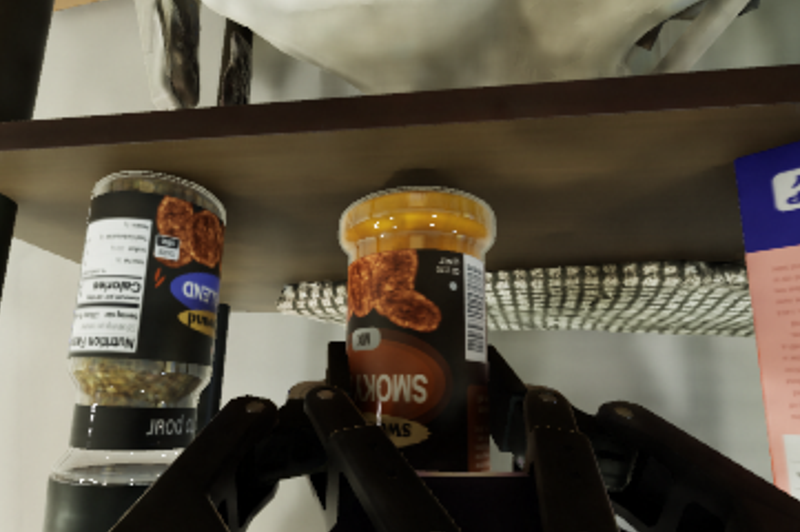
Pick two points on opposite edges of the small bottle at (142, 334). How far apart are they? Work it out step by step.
Actual span ≈ 11.0 cm
Endpoints: (122, 485), (165, 175)
Span in the image = sqrt((165 - 122)^2 + (485 - 175)^2) = 313 px
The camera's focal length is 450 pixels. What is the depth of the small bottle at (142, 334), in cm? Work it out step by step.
Distance from the camera = focal length * actual span / span in the image = 450 * 11.0 / 313 = 15.8 cm
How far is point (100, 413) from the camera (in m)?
0.15
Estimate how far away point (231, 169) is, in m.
0.17
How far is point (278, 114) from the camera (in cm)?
14.4
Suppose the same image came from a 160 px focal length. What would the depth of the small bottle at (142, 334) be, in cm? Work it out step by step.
Distance from the camera = focal length * actual span / span in the image = 160 * 11.0 / 313 = 5.6 cm
